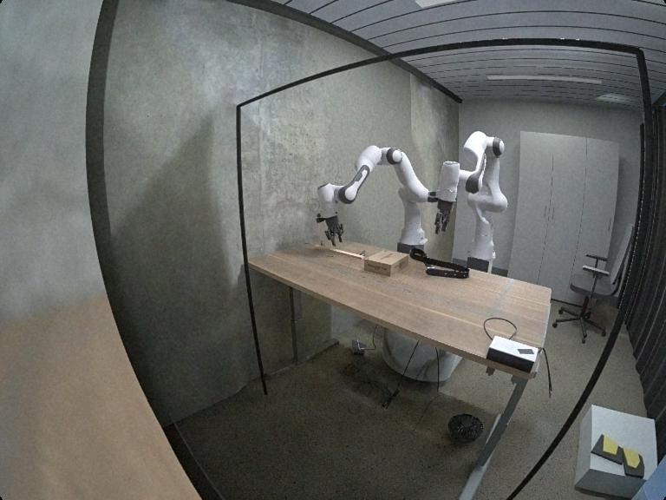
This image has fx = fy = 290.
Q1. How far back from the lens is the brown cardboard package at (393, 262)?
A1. I'd say 1.32 m.

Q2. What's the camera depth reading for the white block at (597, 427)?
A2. It's about 0.85 m away.

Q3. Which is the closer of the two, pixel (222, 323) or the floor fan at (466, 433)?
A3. The closer one is the floor fan at (466, 433).

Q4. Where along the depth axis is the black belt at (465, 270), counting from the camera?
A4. About 1.31 m from the camera.

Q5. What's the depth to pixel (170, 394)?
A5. The depth is 1.28 m.

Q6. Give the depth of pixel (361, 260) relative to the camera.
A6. Around 1.54 m.

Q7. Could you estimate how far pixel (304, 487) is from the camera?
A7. It's 1.01 m away.

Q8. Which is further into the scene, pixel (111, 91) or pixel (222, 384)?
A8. The more distant is pixel (222, 384).

